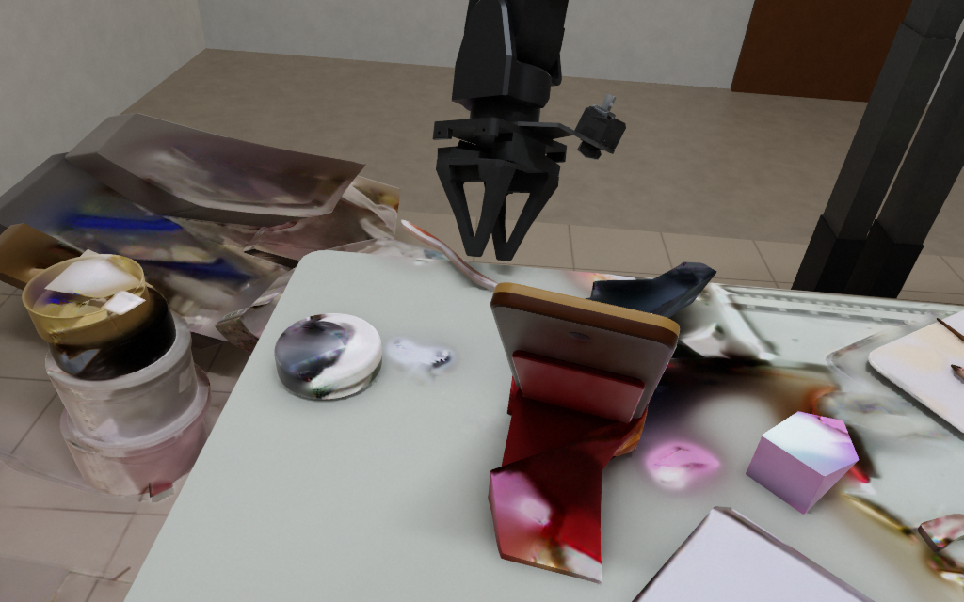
Q: Work out how far the red phone stand seen at (529, 507) is from the camera's viewpoint. Give it in centimetres. Just the number.
A: 38.1
Q: width of the round lid seen at (346, 345)? Give it in centimetres. Just the number.
A: 7.1
Q: depth of the white palette board seen at (921, 356)
Give it in centimetres. Just the number.
A: 51.3
